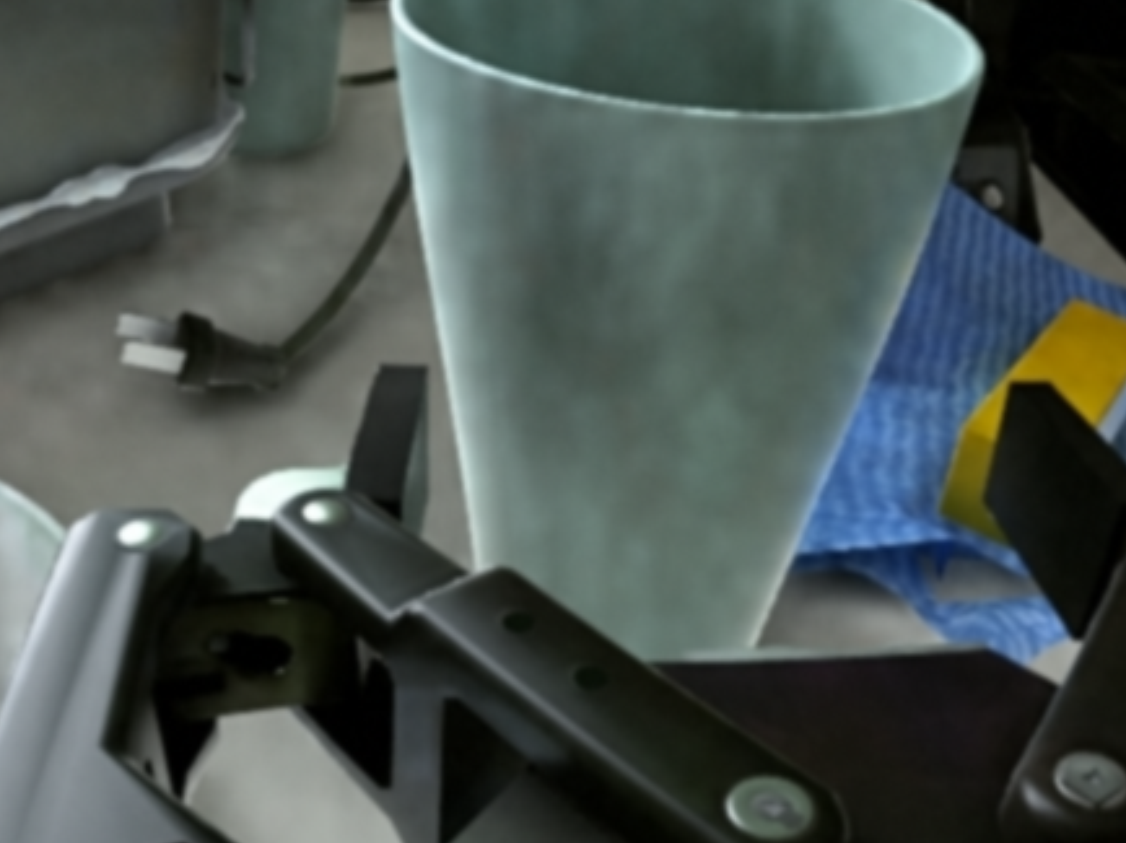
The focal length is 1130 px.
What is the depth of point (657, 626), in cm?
18.5
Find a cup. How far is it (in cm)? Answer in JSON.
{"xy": [678, 322], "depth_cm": 14.4}
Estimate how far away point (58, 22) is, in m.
0.273
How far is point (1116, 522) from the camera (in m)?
0.122
